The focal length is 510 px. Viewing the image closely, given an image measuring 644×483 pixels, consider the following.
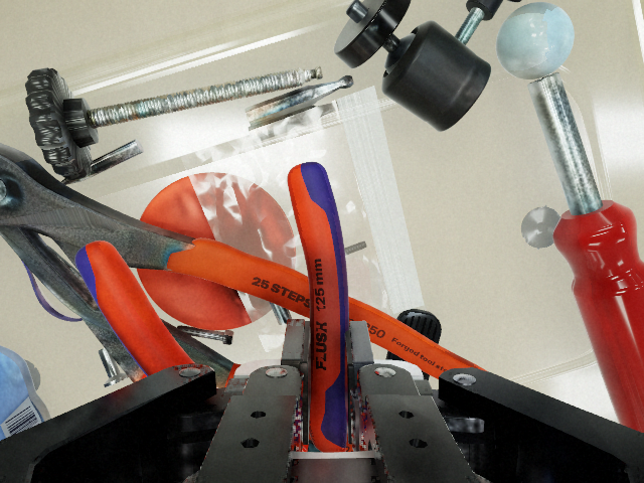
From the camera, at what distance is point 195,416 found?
104 millimetres

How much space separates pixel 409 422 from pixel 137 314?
0.09 m

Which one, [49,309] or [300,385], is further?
[49,309]

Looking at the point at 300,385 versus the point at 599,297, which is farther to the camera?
the point at 599,297

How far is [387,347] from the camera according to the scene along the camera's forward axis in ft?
0.61

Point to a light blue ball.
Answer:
(544, 33)

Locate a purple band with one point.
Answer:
(55,314)

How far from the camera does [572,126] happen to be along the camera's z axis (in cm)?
17.8

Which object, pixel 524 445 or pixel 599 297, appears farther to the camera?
pixel 599 297

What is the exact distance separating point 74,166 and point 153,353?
0.227 feet

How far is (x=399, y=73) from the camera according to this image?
16.5 cm

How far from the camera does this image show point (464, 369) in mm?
112

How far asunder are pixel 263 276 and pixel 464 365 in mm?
81

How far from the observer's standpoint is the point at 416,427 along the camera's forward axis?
82mm

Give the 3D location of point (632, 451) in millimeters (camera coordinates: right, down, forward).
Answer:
(50, 34, 82)

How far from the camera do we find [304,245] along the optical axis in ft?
0.48

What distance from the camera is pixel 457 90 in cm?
16.5

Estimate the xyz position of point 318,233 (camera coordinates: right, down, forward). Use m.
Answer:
(-0.001, -0.002, 0.144)

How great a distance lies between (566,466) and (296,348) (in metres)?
0.07

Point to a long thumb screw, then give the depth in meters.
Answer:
(66, 127), 0.166 meters
